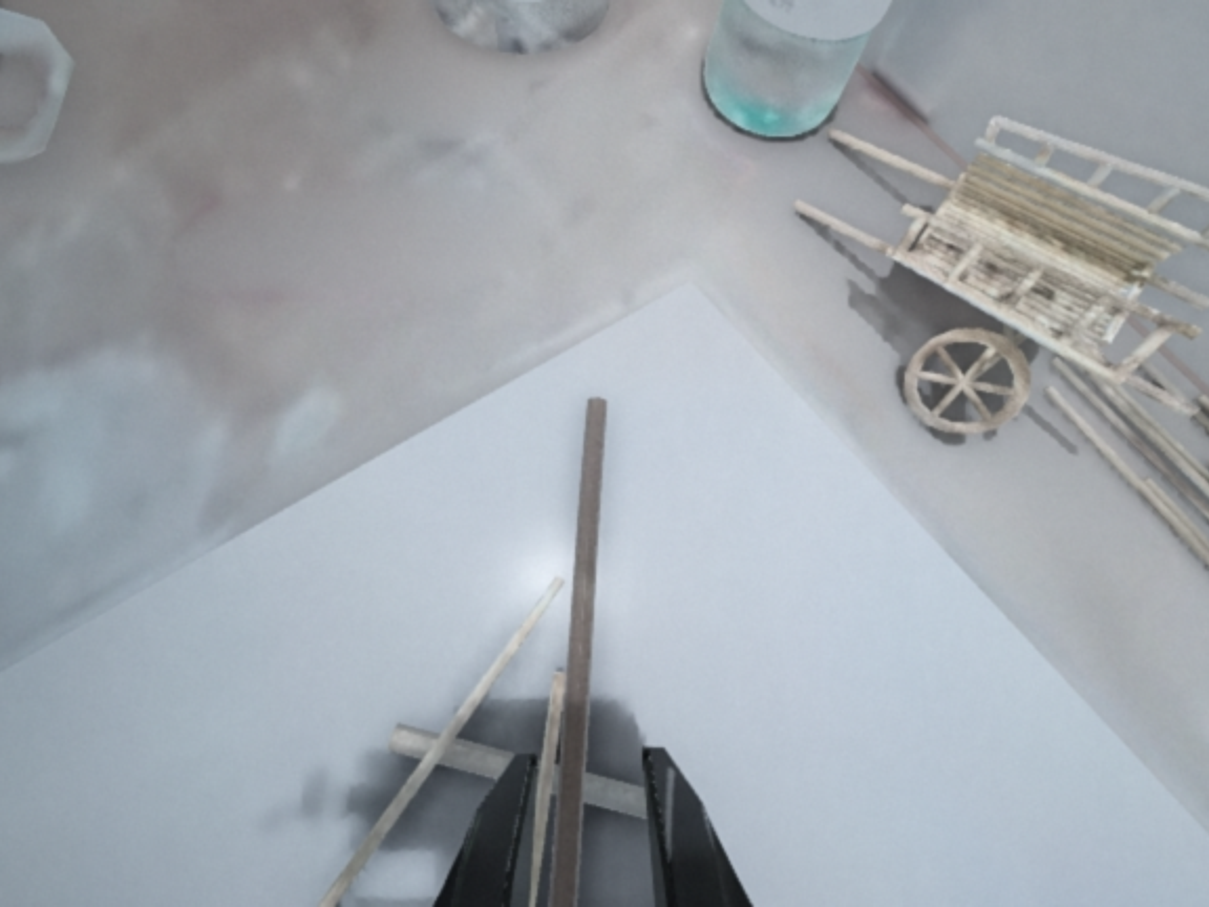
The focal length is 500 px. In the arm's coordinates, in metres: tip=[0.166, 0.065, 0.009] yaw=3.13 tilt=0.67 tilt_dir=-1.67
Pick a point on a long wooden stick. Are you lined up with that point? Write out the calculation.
Long wooden stick: at (1144, 452)
Going straight down, the gripper lands at: (585, 726)
Error right in the picture ≈ 0.211 m
Error up in the picture ≈ 0.086 m
Picture right, in the arm's axes = (cos(yaw), sin(yaw)) = (cos(3.13), sin(3.13)) = (-1.000, 0.012)
Picture up, in the arm's axes = (-sin(yaw), cos(yaw)) = (-0.012, -1.000)
Move = error right × picture right + error up × picture up = 0.211 × (-1.000, 0.012) + 0.086 × (-0.012, -1.000) = (-0.212, -0.083) m
New position = tip + move = (0.166, 0.065) + (-0.212, -0.083) = (-0.046, -0.018) m
Distance to move = √((-0.212)² + (-0.083)²) = 0.228 m
Lined up (within 0.02 m)? 0.228 ≥ 0.02, so no
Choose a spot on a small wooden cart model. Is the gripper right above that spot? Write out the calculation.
Small wooden cart model: at (995, 263)
Going straight down, the gripper lands at: (585, 726)
Error right in the picture ≈ 0.145 m
Error up in the picture ≈ 0.149 m
Picture right, in the arm's axes = (cos(yaw), sin(yaw)) = (cos(3.13), sin(3.13)) = (-1.000, 0.012)
Picture up, in the arm's axes = (-sin(yaw), cos(yaw)) = (-0.012, -1.000)
Move = error right × picture right + error up × picture up = 0.145 × (-1.000, 0.012) + 0.149 × (-0.012, -1.000) = (-0.147, -0.147) m
New position = tip + move = (0.166, 0.065) + (-0.147, -0.147) = (0.019, -0.082) m
Distance to move = √((-0.147)² + (-0.147)²) = 0.208 m
Lined up (within 0.02 m)? 0.208 ≥ 0.02, so no
